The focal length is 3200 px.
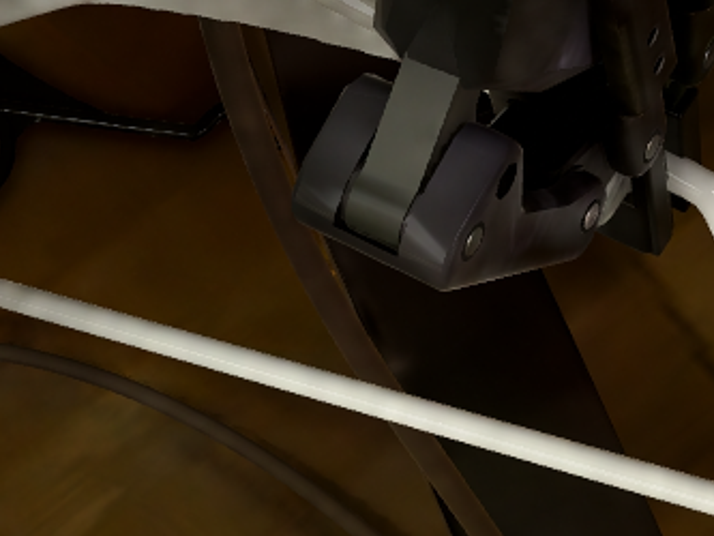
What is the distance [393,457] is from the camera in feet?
4.505

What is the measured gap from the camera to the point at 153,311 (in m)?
1.409

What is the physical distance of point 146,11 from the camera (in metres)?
1.467

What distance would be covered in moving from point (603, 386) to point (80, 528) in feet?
0.764

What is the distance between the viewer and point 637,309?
1389 millimetres

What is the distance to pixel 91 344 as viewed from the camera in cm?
140.6

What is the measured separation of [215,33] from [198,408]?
0.643 meters

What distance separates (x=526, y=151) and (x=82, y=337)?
92.2 cm

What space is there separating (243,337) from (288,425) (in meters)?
0.046

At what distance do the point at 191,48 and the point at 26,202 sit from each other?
0.104 m

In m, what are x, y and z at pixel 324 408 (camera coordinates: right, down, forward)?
(-0.014, 0.061, 1.384)

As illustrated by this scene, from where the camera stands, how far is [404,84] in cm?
45.4

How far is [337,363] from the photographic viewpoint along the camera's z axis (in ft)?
4.567

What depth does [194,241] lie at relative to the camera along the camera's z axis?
1.420 meters

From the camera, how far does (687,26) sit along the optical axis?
0.502 meters

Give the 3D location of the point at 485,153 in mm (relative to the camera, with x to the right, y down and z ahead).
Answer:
(18, -16, 453)

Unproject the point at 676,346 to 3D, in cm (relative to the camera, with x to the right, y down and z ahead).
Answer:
(13.8, 3.4, 138.1)
